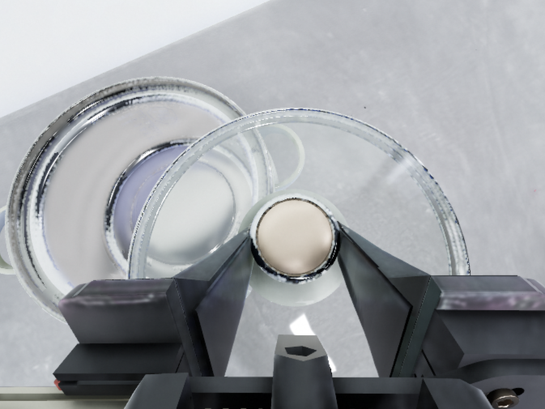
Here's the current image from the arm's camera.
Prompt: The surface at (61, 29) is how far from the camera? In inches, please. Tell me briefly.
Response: The range from the camera to the surface at (61, 29) is 13.8in.

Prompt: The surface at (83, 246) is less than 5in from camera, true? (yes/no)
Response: No.

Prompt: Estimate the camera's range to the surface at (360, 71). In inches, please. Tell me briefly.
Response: In this image, the depth of the surface at (360, 71) is roughly 15.2in.

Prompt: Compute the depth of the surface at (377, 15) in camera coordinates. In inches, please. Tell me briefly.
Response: Relative to the camera, the surface at (377, 15) sits at a depth of 16.2in.

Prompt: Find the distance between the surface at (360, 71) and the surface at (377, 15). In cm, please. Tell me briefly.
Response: The surface at (377, 15) lies at a distance from the surface at (360, 71) of about 12.5cm.

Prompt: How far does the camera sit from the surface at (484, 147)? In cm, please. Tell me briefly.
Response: The distance between the lens and the surface at (484, 147) is 34.0cm.

